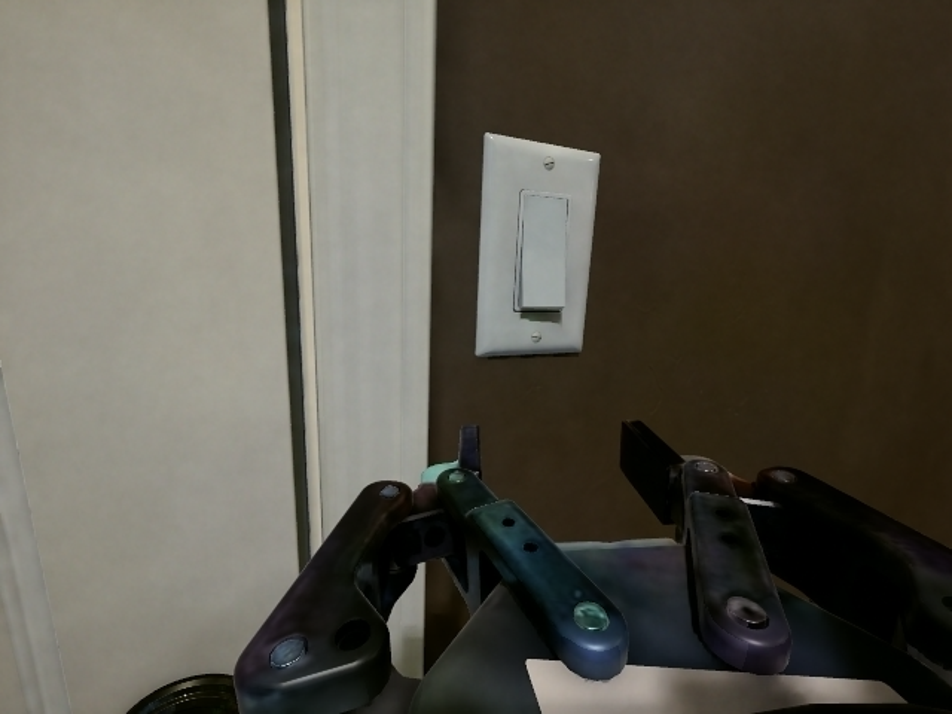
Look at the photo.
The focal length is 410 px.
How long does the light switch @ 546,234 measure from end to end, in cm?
6.1
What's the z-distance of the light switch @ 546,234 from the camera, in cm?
23.2
